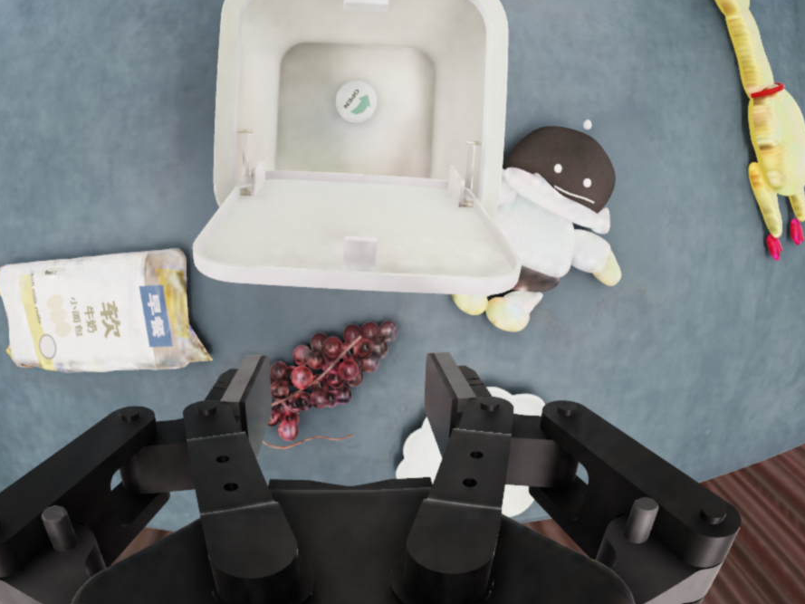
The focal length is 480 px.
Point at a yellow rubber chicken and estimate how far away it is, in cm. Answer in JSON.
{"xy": [783, 176], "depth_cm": 32.8}
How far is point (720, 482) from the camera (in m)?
0.544
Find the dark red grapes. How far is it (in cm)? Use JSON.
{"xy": [358, 353], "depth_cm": 39.4}
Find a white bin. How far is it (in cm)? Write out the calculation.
Pixel: (399, 187)
Endpoints: (214, 118), (504, 133)
Size in the image = √((504 − 214)² + (133 − 118)²) = 290 px
True size ≈ 13.8 cm
Depth = focal length × true size ÷ size in the image = 480 × 13.8 ÷ 290 = 22.8 cm
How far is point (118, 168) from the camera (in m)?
0.382
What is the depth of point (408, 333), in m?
0.409
